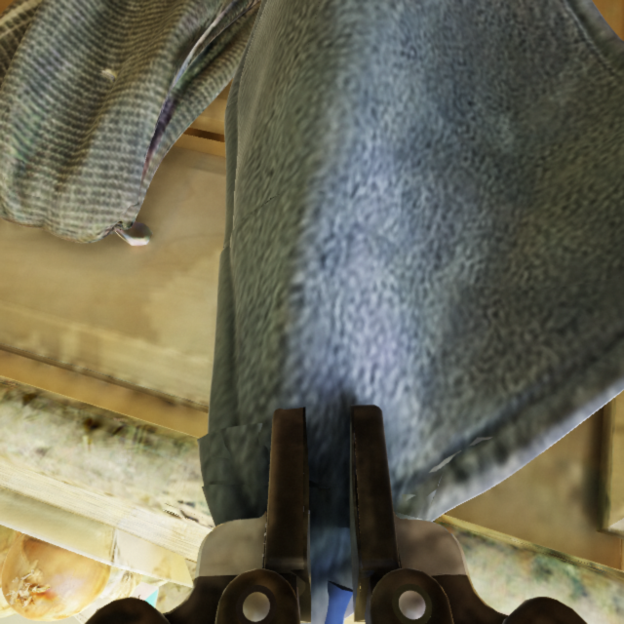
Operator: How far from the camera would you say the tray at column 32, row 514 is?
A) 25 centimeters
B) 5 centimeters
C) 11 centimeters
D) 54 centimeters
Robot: D
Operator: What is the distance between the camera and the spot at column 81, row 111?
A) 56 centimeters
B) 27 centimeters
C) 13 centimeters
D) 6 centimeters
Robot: B
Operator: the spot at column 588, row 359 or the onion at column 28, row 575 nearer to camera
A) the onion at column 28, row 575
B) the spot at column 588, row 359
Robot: B
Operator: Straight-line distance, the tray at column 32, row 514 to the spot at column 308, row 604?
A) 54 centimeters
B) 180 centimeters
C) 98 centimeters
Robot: A
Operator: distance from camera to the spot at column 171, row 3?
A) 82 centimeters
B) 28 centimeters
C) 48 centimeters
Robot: B
